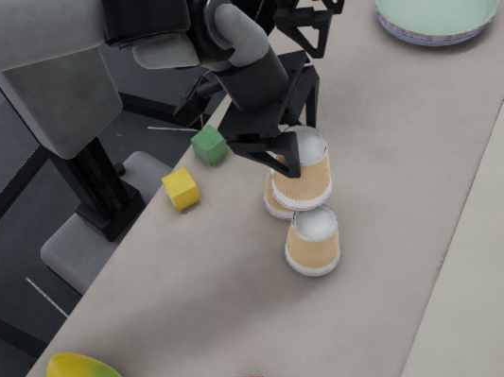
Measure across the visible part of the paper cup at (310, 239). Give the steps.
Real size ≈ 6.6 cm
Edges: (285, 241), (338, 238)
Size in the image = √((338 − 285)² + (241 − 238)²) = 53 px
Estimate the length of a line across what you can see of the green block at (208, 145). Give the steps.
Real size ≈ 5.2 cm
Edges: (198, 133), (220, 158)
Size in the image = √((220 − 198)² + (158 − 133)²) = 33 px
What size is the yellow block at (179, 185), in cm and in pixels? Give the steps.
Real size ≈ 5.3 cm
Edges: (173, 172), (189, 204)
Size in the image = √((189 − 173)² + (204 − 172)²) = 36 px
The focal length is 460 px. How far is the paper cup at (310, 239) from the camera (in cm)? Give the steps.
Depth = focal length × real size ÷ size in the image = 460 × 6.6 ÷ 53 = 57.3 cm
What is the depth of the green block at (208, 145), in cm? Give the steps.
Depth = focal length × real size ÷ size in the image = 460 × 5.2 ÷ 33 = 72.5 cm
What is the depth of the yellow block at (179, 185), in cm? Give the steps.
Depth = focal length × real size ÷ size in the image = 460 × 5.3 ÷ 36 = 67.7 cm
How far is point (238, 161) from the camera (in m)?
0.702
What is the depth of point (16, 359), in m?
1.401
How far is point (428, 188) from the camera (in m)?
0.627
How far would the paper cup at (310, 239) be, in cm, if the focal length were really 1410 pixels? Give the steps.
Depth = focal length × real size ÷ size in the image = 1410 × 6.6 ÷ 53 = 175.6 cm
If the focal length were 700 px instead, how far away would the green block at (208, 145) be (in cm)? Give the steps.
Depth = focal length × real size ÷ size in the image = 700 × 5.2 ÷ 33 = 110.3 cm
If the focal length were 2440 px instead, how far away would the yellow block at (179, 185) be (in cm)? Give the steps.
Depth = focal length × real size ÷ size in the image = 2440 × 5.3 ÷ 36 = 359.2 cm
